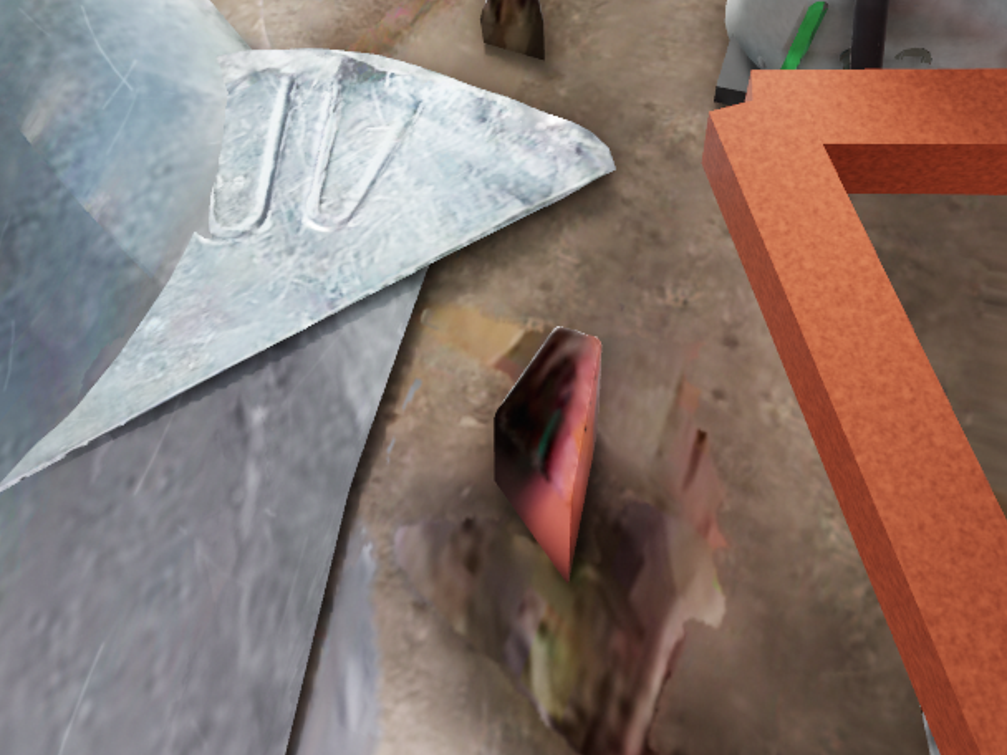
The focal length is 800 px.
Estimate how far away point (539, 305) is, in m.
0.53
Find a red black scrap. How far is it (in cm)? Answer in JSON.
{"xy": [535, 466], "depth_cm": 45.3}
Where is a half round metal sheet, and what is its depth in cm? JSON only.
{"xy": [264, 194], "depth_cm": 56.4}
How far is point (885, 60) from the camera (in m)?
0.53
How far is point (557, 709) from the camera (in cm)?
42.9
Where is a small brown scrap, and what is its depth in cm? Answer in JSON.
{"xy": [509, 12], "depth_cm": 61.1}
